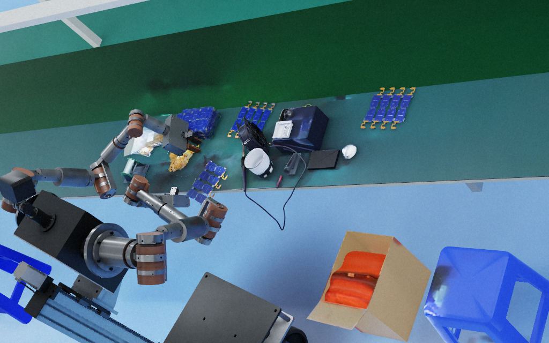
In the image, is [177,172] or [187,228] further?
[177,172]

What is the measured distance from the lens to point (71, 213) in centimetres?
312.4

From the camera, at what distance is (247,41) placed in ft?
13.086

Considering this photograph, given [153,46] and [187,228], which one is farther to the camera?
[153,46]

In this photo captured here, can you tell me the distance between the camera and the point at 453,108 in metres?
3.170

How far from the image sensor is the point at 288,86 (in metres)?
3.702

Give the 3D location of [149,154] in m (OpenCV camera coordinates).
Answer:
(-0.515, -0.072, 3.979)

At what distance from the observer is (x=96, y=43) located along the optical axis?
4628 millimetres

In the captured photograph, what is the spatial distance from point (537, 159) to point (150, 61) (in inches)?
79.74

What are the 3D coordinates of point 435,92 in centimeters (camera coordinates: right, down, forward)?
(54.1, -26.5, 325.0)

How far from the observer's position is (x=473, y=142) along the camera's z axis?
3052mm

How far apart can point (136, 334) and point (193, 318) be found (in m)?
0.494

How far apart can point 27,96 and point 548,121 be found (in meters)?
2.788

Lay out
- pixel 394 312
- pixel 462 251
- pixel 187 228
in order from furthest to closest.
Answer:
1. pixel 394 312
2. pixel 462 251
3. pixel 187 228

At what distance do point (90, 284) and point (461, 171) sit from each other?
4.329 feet

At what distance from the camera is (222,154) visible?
3719 millimetres

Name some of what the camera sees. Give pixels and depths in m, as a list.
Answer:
- white tall cup [257,158]: 3.540 m
- dark soldering station [301,136]: 3.385 m
- white tray [280,130]: 3.461 m
- cardboard box [399,279]: 3.650 m
- blue stool [464,274]: 3.218 m

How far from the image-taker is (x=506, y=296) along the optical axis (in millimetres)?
3137
